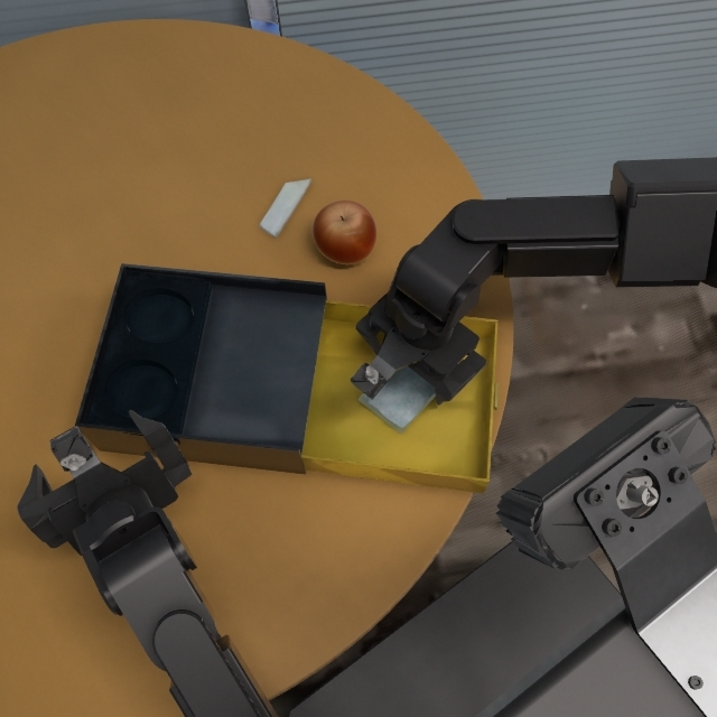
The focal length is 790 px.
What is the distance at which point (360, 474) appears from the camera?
34.67 inches

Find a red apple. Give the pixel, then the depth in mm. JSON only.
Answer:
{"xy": [350, 239], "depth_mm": 954}

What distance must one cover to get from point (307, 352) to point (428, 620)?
2.027 ft

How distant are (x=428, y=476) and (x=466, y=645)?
1.819 ft

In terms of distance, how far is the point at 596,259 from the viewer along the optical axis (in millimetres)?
749

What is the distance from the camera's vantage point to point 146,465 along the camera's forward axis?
0.71 metres

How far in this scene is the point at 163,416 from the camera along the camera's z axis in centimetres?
84.8

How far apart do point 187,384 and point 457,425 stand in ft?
1.01

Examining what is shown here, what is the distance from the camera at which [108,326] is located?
35.37 inches

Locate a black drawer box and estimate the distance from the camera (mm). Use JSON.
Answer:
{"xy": [243, 371], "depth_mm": 890}

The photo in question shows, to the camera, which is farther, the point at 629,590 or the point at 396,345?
the point at 396,345

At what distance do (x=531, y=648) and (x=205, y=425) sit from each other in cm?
72.4

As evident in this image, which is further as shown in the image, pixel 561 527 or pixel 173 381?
pixel 173 381

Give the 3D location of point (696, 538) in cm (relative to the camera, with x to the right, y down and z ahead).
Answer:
(14.5, 7.7, 34.0)

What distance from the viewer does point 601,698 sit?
0.33 metres

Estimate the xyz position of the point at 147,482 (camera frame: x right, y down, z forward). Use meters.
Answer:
(-0.193, 0.113, 0.725)

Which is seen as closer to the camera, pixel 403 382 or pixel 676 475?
pixel 676 475

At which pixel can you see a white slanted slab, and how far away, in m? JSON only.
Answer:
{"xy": [272, 227], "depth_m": 1.036}

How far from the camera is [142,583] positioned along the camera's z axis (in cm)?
64.1

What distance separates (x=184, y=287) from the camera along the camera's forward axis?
921mm
